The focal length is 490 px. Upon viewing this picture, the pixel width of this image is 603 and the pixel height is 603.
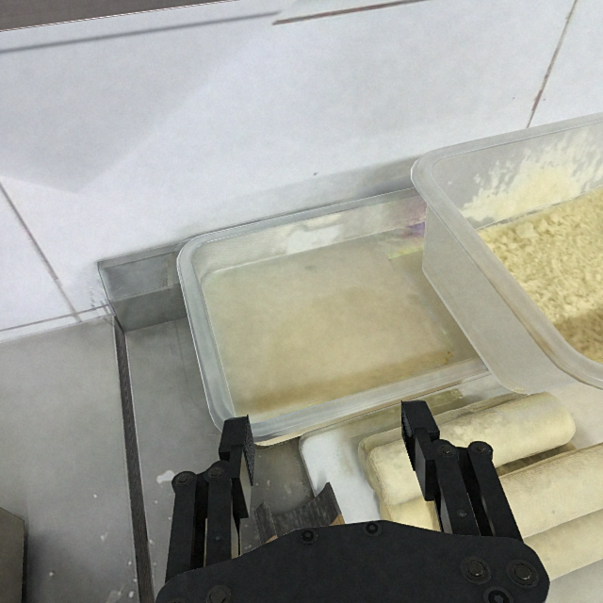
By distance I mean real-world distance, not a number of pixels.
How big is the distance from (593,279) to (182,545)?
0.463 metres

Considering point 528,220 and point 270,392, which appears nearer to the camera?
point 270,392

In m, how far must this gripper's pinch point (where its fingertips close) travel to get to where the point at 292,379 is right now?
0.296

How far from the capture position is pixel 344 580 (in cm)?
11.3

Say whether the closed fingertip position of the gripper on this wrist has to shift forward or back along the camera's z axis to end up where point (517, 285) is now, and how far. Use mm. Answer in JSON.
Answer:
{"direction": "forward", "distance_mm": 153}

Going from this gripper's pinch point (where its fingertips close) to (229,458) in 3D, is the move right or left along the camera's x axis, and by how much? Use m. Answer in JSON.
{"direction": "left", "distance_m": 0.033}

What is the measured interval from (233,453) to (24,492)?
1.444 ft

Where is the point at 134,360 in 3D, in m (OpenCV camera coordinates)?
(-0.199, 0.070, 0.579)

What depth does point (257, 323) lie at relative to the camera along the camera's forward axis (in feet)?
1.693

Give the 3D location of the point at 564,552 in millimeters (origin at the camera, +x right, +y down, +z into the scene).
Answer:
(212, 202, 391)

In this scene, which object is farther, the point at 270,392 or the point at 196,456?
the point at 196,456

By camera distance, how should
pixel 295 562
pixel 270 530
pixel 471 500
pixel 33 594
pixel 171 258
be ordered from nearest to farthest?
pixel 295 562 < pixel 471 500 < pixel 270 530 < pixel 33 594 < pixel 171 258

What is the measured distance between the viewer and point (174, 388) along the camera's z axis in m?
0.555

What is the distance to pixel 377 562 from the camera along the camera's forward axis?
0.380 ft

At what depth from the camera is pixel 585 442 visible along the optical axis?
1.614 ft

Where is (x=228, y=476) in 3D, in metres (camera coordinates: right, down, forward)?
(-0.022, 0.054, 0.149)

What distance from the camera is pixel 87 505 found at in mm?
479

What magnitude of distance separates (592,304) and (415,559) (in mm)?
408

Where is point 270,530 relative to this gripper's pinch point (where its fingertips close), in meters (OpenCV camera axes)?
(-0.034, 0.145, 0.222)

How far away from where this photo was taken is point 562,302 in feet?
1.448

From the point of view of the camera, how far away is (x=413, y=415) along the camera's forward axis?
0.166 meters

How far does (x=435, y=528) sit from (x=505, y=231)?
295mm

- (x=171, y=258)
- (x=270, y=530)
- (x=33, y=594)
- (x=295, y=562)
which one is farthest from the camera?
(x=171, y=258)

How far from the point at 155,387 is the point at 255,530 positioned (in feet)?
0.643

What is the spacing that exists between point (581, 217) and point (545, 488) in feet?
0.946

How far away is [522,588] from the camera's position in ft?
0.350

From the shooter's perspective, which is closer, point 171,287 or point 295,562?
point 295,562
